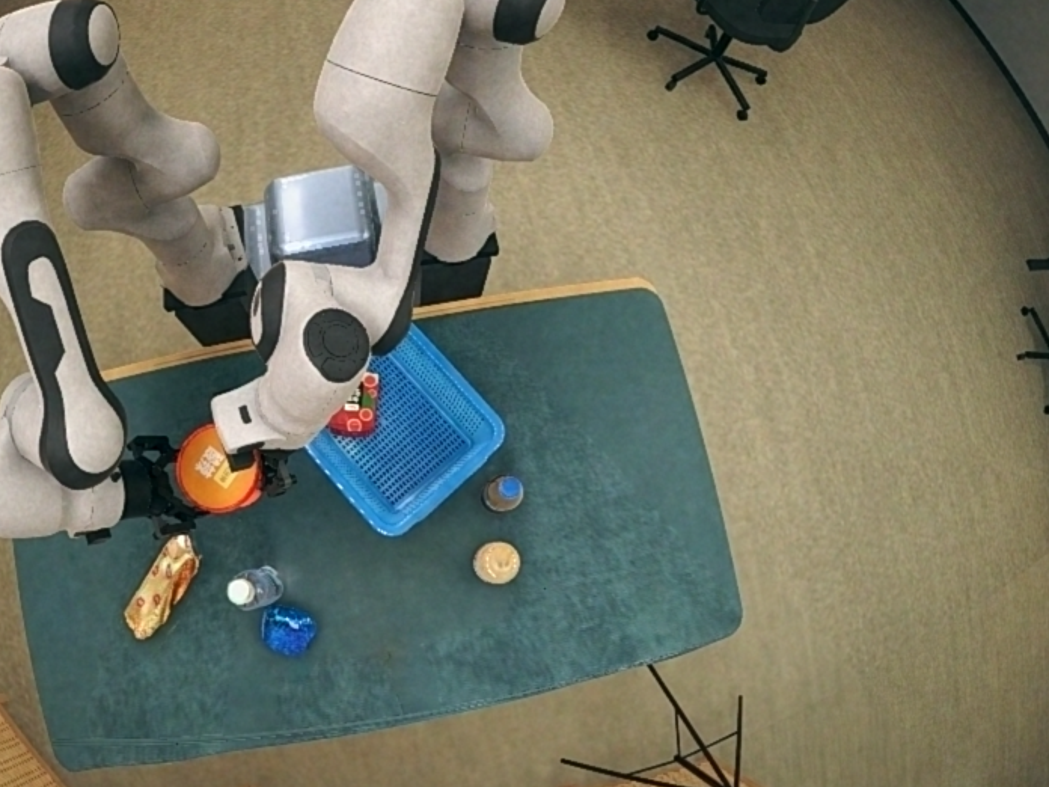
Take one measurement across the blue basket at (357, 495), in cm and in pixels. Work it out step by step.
Physical span: about 26.8 cm
Edges: (340, 489), (462, 377)
Apparent span = sqrt((462 - 340)^2 + (489 - 377)^2) = 166 px
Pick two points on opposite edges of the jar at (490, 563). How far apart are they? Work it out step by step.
Physical span: about 7.2 cm
Edges: (475, 563), (519, 563)
Apparent span = 519 - 475 = 44 px
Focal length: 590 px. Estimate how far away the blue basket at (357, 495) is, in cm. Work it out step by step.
Depth = focal length * physical span / apparent span = 590 * 26.8 / 166 = 95.3 cm
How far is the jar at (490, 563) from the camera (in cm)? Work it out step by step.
Depth = focal length * physical span / apparent span = 590 * 7.2 / 44 = 96.5 cm
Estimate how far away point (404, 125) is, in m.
0.472
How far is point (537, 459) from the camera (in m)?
1.061
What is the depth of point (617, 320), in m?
1.141
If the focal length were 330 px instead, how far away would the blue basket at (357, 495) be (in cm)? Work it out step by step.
Depth = focal length * physical span / apparent span = 330 * 26.8 / 166 = 53.3 cm
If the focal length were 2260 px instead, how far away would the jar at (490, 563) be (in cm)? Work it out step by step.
Depth = focal length * physical span / apparent span = 2260 * 7.2 / 44 = 369.8 cm
